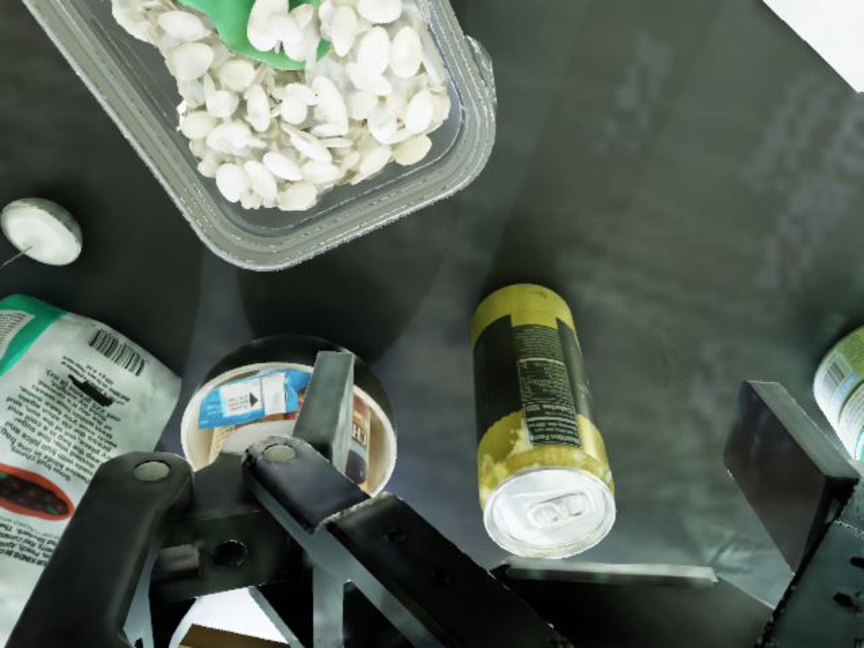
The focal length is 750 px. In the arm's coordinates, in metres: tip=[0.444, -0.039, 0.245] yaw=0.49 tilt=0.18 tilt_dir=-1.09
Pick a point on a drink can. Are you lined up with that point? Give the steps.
Drink can: at (532, 442)
Going straight down, the gripper lands at: (491, 97)
Gap right in the picture ~ 0.022 m
Gap up in the picture ~ -0.099 m
Picture right, in the arm's axes = (cos(yaw), sin(yaw)) = (cos(0.49), sin(0.49)) = (0.882, 0.471)
Picture up, in the arm's axes = (-sin(yaw), cos(yaw)) = (-0.471, 0.882)
Move = gap right * picture right + gap up * picture up = 0.022 * (0.882, 0.471) + (-0.099) * (-0.471, 0.882) = (0.066, -0.077) m
New position = tip + move = (0.444, -0.039) + (0.066, -0.077) = (0.510, -0.116) m
Length of the move = sqrt(0.066**2 + (-0.077)**2) = 0.101 m
Lined up (within 0.02 m)? 0.101 >= 0.02, so no
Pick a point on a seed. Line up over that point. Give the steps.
Seed: at (257, 15)
Going straight down, the gripper lands at: (491, 97)
Gap right in the picture ~ -0.100 m
Gap up in the picture ~ 0.038 m
Picture right, in the arm's axes = (cos(yaw), sin(yaw)) = (cos(0.49), sin(0.49)) = (0.882, 0.471)
Picture up, in the arm's axes = (-sin(yaw), cos(yaw)) = (-0.471, 0.882)
Move = gap right * picture right + gap up * picture up = -0.100 * (0.882, 0.471) + 0.038 * (-0.471, 0.882) = (-0.106, -0.014) m
New position = tip + move = (0.444, -0.039) + (-0.106, -0.014) = (0.338, -0.053) m
Length of the move = sqrt((-0.106)**2 + (-0.014)**2) = 0.107 m
Already lined up (within 0.02 m)? 0.107 >= 0.02, so no
